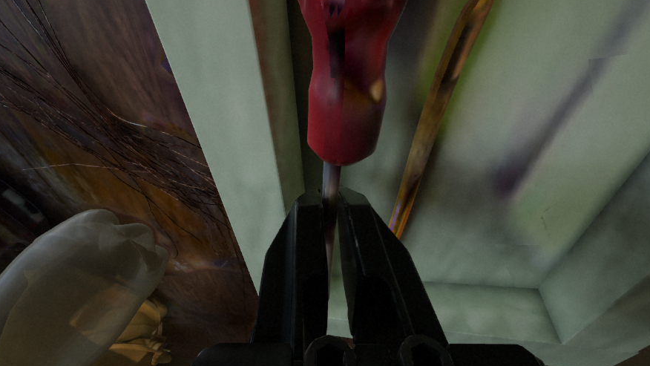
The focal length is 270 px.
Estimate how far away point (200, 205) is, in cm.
25.2
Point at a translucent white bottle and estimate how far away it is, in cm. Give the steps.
Location: (18, 314)
Opposite edges: (2, 270), (94, 362)
Apparent size = sqrt((94 - 2)**2 + (362 - 270)**2) = 130 px
Real size ~ 10.5 cm
Distance = focal length * real size / apparent size = 270 * 10.5 / 130 = 21.8 cm
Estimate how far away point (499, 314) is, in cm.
15.4
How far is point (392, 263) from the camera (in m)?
0.07
